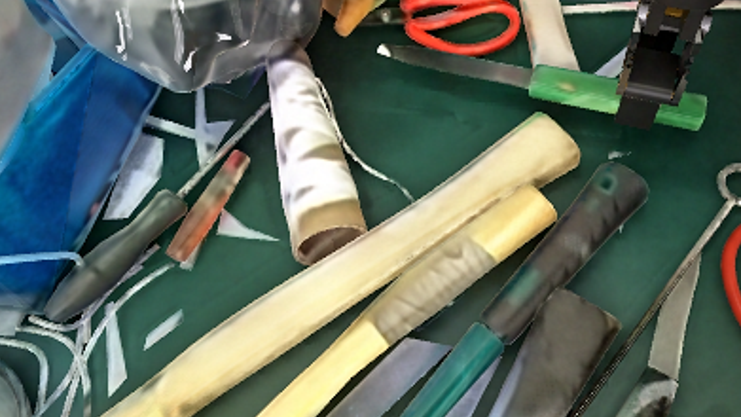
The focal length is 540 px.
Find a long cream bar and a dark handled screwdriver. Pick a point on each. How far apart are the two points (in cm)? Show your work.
Long cream bar: at (421, 234), depth ≈ 33.6 cm
Dark handled screwdriver: at (160, 211), depth ≈ 36.6 cm
Difference across the image ≈ 17.8 cm
Depth difference = 36.6 - 33.6 = 3.0 cm
Straight-line distance = √(difference across the image² + depth difference²) = √(17.8² + 3.0²) = 18.1 cm
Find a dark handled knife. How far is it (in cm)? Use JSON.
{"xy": [645, 410], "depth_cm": 28.9}
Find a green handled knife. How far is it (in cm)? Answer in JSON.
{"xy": [560, 88], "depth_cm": 37.3}
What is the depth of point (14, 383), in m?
0.325
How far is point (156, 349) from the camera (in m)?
0.337
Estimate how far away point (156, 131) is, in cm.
42.9
